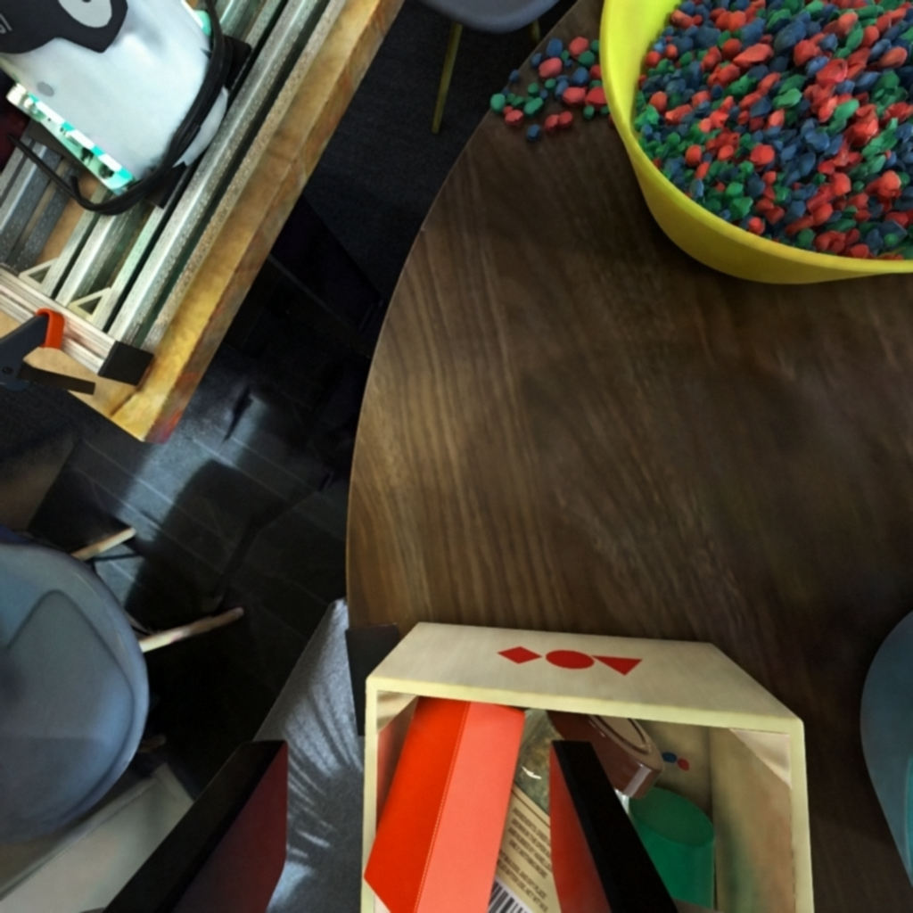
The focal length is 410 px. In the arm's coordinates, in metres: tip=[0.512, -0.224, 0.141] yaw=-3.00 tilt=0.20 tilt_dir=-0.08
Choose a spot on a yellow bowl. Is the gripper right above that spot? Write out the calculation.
Yellow bowl: at (621, 24)
Going straight down, the gripper lands at: (495, 602)
Offset right in the picture ≈ 0.055 m
Offset up in the picture ≈ 0.222 m
Picture right, in the arm's axes = (cos(yaw), sin(yaw)) = (cos(-3.00), sin(-3.00)) = (-0.990, -0.141)
Picture up, in the arm's axes = (-sin(yaw), cos(yaw)) = (0.141, -0.990)
Move = offset right · picture right + offset up · picture up = 0.055 · (-0.990, -0.141) + 0.222 · (0.141, -0.990) = (-0.023, -0.228) m
Target = tip + move = (0.512, -0.224) + (-0.023, -0.228) = (0.489, -0.452) m
Distance to move = √((-0.023)² + (-0.228)²) = 0.229 m
Lined up (within 0.02 m)? 0.229 ≥ 0.02, so no
